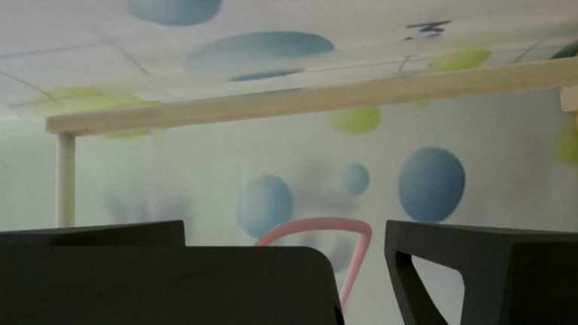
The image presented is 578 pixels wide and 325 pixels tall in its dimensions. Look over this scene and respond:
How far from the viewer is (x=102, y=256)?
0.217 ft

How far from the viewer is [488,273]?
0.078 m

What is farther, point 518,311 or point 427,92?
point 427,92

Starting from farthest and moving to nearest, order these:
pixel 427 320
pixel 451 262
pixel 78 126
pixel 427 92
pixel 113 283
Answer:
pixel 78 126
pixel 427 92
pixel 427 320
pixel 451 262
pixel 113 283

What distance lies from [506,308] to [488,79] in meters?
0.223

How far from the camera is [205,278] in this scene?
61 mm

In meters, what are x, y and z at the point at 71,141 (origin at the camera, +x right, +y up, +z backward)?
(-0.174, 0.017, -0.307)

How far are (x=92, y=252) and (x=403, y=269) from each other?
0.329 feet

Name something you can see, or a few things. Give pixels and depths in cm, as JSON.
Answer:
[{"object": "pink wire hanger", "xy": [351, 278], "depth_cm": 14.2}]

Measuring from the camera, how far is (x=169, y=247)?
6.8 cm

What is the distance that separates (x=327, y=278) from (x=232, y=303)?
0.016 meters

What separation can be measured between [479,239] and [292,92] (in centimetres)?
21.0

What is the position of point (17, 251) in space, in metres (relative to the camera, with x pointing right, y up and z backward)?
(-0.047, -0.016, -0.067)

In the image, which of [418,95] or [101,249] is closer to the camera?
[101,249]

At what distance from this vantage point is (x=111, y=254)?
0.067 metres

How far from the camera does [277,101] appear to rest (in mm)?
276

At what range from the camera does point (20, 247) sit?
6.8 centimetres

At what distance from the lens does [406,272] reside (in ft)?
0.429
